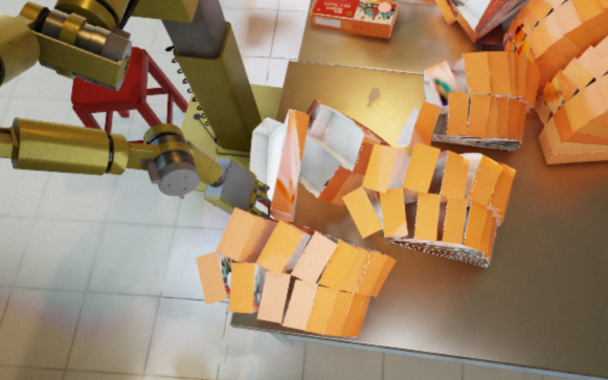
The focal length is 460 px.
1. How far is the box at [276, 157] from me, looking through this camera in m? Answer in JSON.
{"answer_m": 1.199}
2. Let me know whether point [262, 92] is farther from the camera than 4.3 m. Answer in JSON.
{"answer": false}
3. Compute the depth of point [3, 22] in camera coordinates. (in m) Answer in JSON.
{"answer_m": 0.721}
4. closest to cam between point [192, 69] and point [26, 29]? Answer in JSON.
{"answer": "point [26, 29]"}
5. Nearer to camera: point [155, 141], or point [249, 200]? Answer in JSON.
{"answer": "point [155, 141]"}
